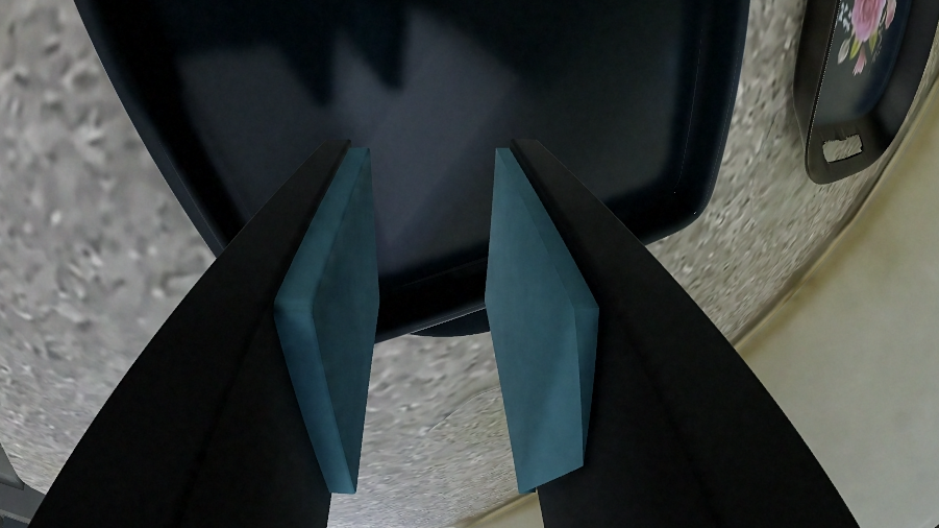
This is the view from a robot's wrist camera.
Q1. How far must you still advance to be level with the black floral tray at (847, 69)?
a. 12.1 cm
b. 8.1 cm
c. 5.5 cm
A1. a

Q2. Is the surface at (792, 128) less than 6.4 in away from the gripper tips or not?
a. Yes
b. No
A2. b

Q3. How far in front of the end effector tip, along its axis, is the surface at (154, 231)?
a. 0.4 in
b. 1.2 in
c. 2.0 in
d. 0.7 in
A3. c

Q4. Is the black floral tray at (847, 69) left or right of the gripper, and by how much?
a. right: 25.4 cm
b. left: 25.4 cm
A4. a

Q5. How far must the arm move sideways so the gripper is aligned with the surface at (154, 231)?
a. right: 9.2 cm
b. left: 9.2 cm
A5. b

